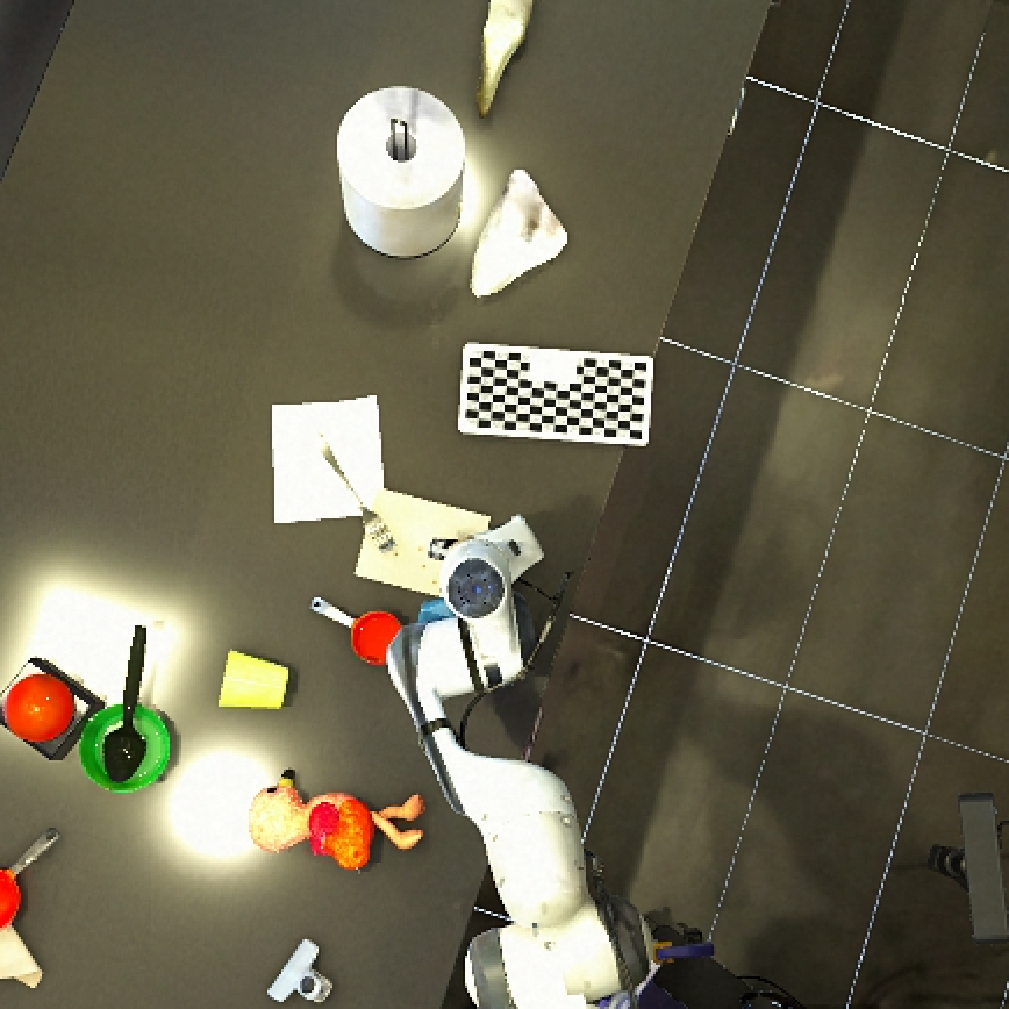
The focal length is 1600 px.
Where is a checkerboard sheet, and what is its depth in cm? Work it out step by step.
Location: (573, 389)
Endpoints: (460, 387), (650, 401)
Span in pixels = sqrt((650 - 460)^2 + (401 - 387)^2) = 191 px
True span: about 27.5 cm
Depth = focal length * true span / span in pixels = 1600 * 27.5 / 191 = 230.4 cm
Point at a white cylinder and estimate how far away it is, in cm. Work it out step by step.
Location: (401, 194)
Endpoints: (340, 172), (464, 172)
Span in pixels = 464 - 340 = 124 px
True span: about 16.4 cm
Depth = focal length * true span / span in pixels = 1600 * 16.4 / 124 = 211.6 cm
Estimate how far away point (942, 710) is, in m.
3.276
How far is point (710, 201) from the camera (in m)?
3.357
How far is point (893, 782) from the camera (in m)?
3.244
